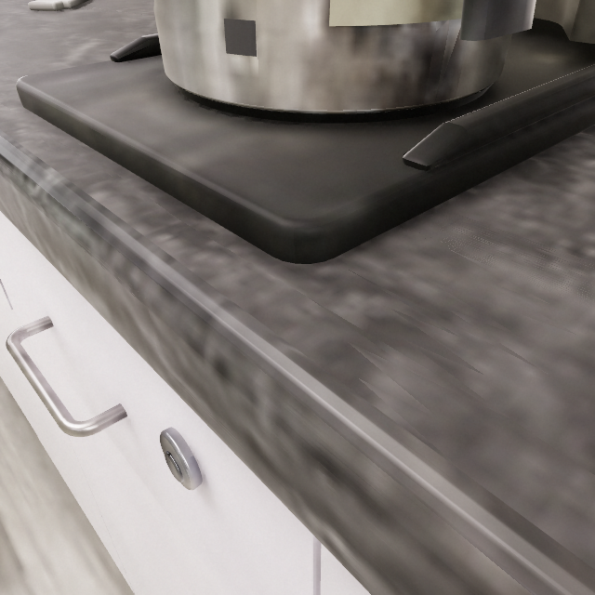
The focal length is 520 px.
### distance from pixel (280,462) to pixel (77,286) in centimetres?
roughly 12 centimeters

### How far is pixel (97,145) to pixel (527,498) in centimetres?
Around 19 centimeters, point to point.

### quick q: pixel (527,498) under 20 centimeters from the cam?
yes

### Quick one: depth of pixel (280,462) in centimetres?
Its depth is about 12 centimeters.

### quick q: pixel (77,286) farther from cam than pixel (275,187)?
yes

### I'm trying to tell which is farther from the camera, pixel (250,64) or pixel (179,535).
Pixel (179,535) lies farther out.

